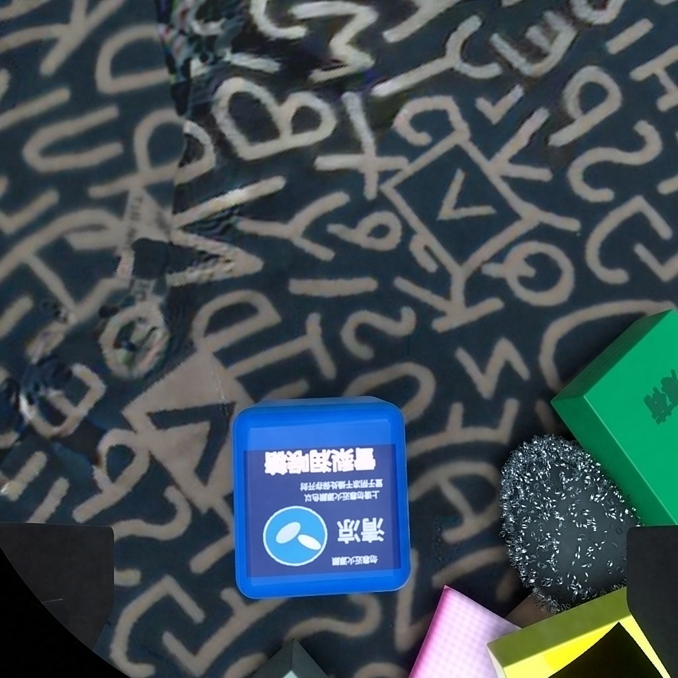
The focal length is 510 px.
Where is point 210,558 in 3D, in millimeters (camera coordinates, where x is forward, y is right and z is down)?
(200, -51, 87)

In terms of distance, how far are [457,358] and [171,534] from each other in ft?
0.443

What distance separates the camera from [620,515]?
0.180 metres

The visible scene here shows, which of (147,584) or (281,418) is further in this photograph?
(147,584)

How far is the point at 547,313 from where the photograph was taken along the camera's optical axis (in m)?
0.213

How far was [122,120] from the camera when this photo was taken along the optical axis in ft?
0.692

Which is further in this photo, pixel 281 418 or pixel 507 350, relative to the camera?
pixel 507 350

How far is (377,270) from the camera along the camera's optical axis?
210mm

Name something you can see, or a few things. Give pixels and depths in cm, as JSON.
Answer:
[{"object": "scourer", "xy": [551, 506], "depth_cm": 18.1}, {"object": "blue plastic container", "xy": [295, 480], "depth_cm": 14.8}]

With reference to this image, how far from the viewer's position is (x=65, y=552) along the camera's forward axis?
0.073 meters

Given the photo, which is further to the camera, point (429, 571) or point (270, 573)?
point (429, 571)

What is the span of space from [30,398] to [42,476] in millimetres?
31

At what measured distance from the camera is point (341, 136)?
214 mm

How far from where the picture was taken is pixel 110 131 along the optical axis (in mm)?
210

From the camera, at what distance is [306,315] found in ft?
0.682

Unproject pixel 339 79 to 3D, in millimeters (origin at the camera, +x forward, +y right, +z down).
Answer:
(216, 0, -111)

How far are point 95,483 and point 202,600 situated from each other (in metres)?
0.063

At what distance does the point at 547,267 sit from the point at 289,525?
0.489ft
